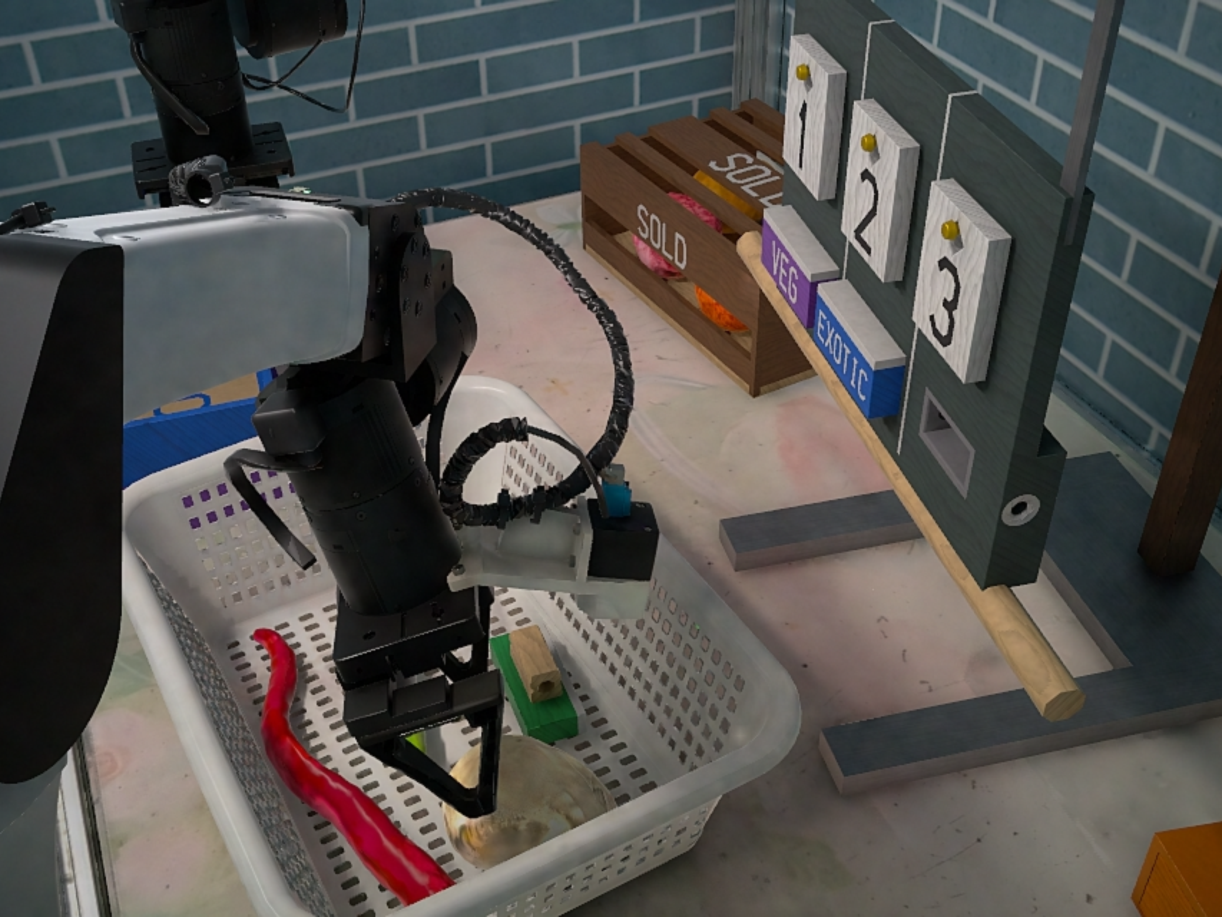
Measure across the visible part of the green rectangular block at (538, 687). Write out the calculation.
Physical span ≈ 6.5 cm
Edge pixels: (515, 630), (560, 739)
Span in pixels = √((560 - 515)² + (739 - 630)²) = 118 px
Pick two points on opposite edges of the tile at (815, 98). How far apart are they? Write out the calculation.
Physical span ≈ 7.2 cm
Edge pixels: (810, 191), (819, 44)
Span in pixels = √((819 - 810)² + (191 - 44)²) = 147 px
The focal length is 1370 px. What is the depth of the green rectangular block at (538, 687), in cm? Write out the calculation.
Distance from the camera = focal length · physical span / span in pixels = 1370 · 6.5 / 118 = 75.5 cm
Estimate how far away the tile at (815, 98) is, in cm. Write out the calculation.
Distance from the camera = focal length · physical span / span in pixels = 1370 · 7.2 / 147 = 67.1 cm
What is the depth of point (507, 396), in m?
0.843
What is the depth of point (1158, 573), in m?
0.823
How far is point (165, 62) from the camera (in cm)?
83.8
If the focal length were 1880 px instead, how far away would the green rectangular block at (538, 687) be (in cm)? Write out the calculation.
Distance from the camera = focal length · physical span / span in pixels = 1880 · 6.5 / 118 = 103.6 cm
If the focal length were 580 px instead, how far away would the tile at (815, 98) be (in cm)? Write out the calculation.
Distance from the camera = focal length · physical span / span in pixels = 580 · 7.2 / 147 = 28.4 cm
